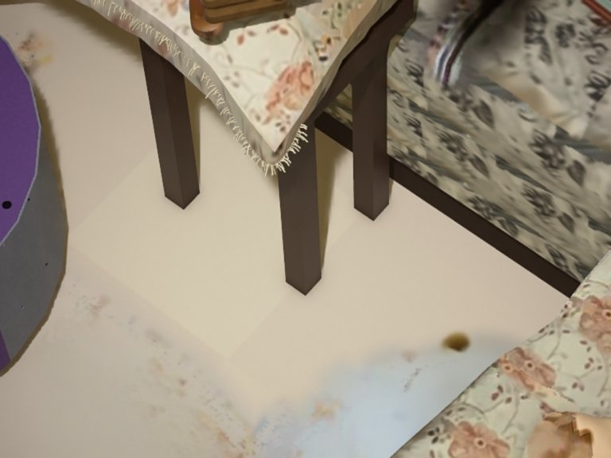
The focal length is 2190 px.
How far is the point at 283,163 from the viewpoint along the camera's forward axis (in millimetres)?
2715

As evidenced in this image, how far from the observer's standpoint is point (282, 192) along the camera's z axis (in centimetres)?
278.2

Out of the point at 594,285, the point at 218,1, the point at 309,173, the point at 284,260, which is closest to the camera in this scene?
the point at 218,1

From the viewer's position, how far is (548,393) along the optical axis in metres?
2.401

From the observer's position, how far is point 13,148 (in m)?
2.759

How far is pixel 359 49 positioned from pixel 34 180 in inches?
18.28

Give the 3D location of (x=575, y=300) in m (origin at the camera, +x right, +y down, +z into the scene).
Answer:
(0.305, 0.081, 2.466)

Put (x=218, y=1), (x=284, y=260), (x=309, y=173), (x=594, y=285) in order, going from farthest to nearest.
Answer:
(x=284, y=260), (x=309, y=173), (x=594, y=285), (x=218, y=1)

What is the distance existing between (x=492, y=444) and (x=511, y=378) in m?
0.084

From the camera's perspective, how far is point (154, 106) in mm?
2860

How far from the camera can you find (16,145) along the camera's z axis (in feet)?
9.056

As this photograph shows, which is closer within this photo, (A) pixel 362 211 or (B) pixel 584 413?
(B) pixel 584 413

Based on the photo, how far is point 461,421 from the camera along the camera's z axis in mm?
2386

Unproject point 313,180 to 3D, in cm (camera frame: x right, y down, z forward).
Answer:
(1.1, -6.2, 276.5)

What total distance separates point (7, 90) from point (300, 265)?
0.455m

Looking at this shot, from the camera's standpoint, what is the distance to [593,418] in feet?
7.729

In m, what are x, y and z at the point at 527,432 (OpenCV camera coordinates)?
(0.241, 0.221, 2.376)

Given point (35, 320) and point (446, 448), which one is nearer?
point (446, 448)

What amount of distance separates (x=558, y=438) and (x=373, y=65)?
0.596 metres

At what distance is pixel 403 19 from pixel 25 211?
1.741 feet

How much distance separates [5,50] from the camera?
9.293 feet

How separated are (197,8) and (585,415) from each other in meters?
0.608

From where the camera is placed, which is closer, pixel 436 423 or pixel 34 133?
pixel 436 423
